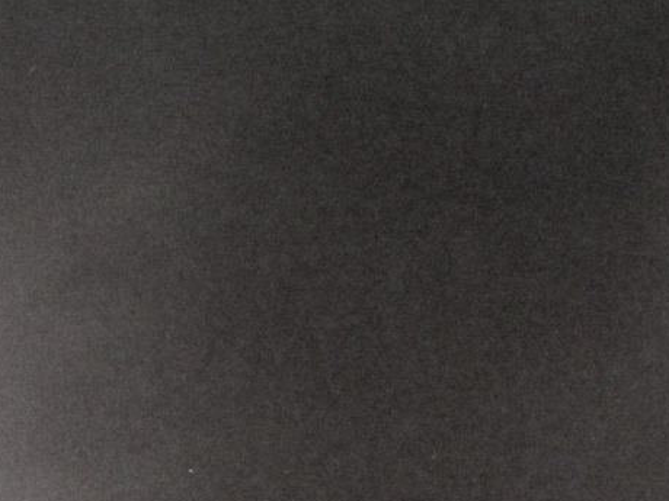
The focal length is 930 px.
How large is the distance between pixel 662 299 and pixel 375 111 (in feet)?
0.307

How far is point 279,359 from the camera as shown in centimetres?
25.7

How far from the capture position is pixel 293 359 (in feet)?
0.843

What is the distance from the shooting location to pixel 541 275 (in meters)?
0.252

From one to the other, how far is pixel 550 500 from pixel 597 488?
0.045 ft

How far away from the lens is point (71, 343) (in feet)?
0.852

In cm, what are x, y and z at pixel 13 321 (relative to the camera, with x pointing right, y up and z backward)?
(-8.8, -2.0, -26.0)

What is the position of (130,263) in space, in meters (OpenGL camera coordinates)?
(-0.055, -0.004, -0.256)

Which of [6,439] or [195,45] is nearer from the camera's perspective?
[195,45]

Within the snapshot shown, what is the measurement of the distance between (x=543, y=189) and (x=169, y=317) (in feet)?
0.352

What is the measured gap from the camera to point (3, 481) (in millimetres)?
268

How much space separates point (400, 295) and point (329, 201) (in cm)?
3.2

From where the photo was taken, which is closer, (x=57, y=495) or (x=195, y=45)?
(x=195, y=45)

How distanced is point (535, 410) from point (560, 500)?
0.092 feet

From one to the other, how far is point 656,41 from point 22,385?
195 millimetres

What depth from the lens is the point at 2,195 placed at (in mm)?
255

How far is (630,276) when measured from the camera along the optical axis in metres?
0.250

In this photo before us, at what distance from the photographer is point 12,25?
0.810 feet

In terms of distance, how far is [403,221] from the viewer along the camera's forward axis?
0.822 feet

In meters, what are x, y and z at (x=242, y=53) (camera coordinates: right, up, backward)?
(-0.024, 0.052, -0.245)
